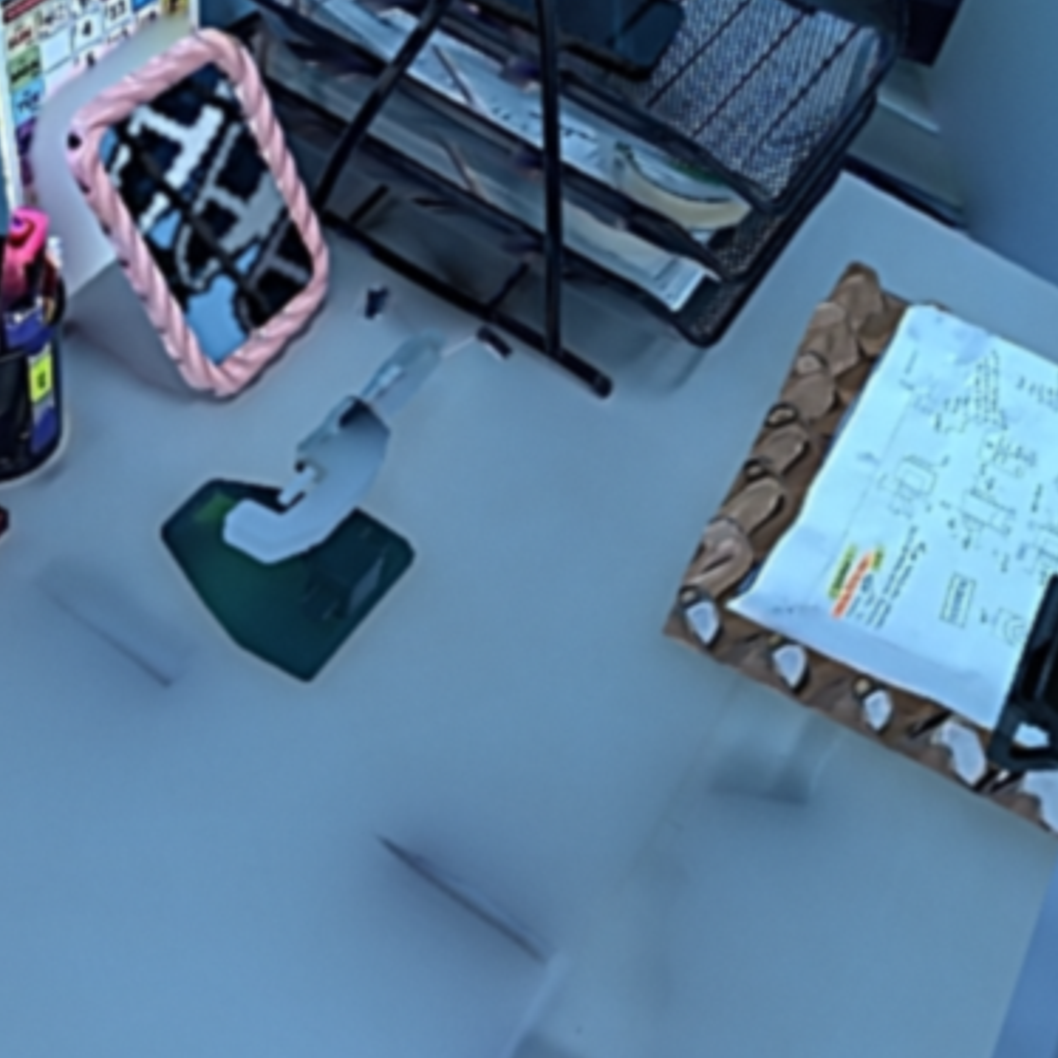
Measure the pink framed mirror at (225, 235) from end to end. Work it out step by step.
True size ≈ 17.7 cm
Opposite edges: (136, 70), (284, 342)
Apparent size = √((284 − 136)² + (342 − 70)²) = 310 px
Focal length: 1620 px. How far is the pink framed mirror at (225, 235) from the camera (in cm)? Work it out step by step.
Distance = focal length × true size ÷ apparent size = 1620 × 17.7 ÷ 310 = 92.5 cm
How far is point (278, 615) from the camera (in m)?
0.820
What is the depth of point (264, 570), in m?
0.833
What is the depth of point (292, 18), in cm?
92.1
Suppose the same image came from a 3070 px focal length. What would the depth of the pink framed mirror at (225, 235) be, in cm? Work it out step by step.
Distance = focal length × true size ÷ apparent size = 3070 × 17.7 ÷ 310 = 175.3 cm
